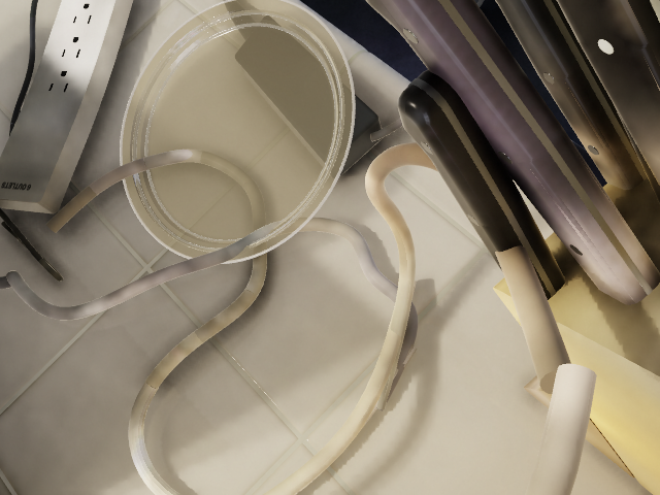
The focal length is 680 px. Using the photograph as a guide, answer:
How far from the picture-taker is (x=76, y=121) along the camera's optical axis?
46.7 centimetres

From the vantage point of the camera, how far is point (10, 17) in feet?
1.81

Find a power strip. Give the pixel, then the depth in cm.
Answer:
[96, 42], 48.6 cm

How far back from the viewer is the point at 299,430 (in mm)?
395

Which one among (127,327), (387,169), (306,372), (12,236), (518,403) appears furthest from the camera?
(12,236)

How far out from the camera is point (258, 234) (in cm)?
41.8

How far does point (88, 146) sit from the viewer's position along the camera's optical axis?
0.49 m

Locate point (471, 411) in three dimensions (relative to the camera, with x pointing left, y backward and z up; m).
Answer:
(-0.078, -0.378, -0.090)

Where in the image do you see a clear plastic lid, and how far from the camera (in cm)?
(285, 135), 42.9 cm

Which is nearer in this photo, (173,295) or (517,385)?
(517,385)

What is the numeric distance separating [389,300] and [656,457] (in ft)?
0.57

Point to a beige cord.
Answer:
[259,262]

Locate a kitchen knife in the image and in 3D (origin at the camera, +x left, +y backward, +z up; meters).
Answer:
(434, 113), at (-0.025, -0.167, 0.032)

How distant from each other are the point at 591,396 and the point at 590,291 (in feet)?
0.22

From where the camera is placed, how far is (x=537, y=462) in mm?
151

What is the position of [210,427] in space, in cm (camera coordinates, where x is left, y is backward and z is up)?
(7.1, -40.6, -10.7)

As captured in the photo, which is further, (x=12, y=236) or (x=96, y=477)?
(x=12, y=236)

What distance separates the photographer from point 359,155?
434mm

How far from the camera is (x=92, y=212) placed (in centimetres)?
47.3

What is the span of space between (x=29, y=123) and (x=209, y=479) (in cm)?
27.3

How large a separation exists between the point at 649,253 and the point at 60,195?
14.75 inches
